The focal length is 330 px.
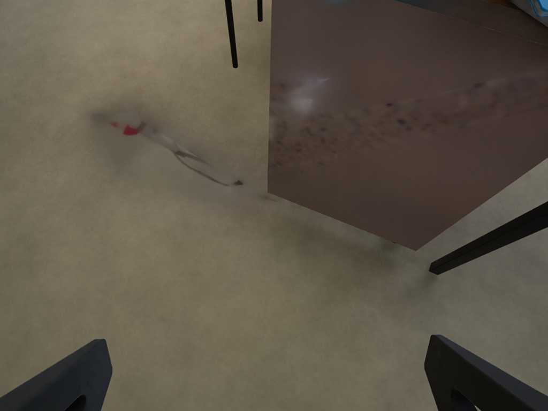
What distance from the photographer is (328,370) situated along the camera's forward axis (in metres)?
0.904

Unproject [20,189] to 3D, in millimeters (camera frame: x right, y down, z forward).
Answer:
(-837, -54, 1100)

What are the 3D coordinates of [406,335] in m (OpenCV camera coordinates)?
(0.374, 0.366, 0.943)

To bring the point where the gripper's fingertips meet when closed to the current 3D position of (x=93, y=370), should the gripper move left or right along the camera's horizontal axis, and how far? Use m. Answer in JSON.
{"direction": "left", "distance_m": 0.049}

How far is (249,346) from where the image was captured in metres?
0.924

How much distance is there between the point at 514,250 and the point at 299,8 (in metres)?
1.005

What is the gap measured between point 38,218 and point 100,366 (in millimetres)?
1189

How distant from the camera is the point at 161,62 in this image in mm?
1331

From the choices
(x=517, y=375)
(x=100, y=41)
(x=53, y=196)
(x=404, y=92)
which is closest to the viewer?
(x=404, y=92)

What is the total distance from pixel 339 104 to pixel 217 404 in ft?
2.603

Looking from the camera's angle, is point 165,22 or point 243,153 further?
point 165,22

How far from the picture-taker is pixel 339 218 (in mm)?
1006

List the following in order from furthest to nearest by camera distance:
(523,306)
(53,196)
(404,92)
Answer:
(53,196) > (523,306) > (404,92)

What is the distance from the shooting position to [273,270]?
1.009 metres

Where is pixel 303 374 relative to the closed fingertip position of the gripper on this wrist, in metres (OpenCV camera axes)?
(0.080, 0.410, 0.794)

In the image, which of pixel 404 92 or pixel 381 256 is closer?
pixel 404 92

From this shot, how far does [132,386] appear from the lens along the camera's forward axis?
0.880 meters

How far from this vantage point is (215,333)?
936 mm

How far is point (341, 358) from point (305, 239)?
350 millimetres

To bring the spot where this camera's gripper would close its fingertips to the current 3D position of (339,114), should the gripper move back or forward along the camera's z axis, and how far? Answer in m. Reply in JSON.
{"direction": "forward", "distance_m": 0.532}

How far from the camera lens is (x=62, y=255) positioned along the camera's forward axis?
1.015 meters

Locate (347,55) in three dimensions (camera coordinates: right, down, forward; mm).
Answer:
(114, -234, 520)

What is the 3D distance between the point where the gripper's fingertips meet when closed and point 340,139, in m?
0.635

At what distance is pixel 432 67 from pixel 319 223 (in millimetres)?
650

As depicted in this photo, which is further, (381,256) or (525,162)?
(381,256)

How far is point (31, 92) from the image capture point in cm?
125.9

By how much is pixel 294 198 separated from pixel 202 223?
1.006 feet
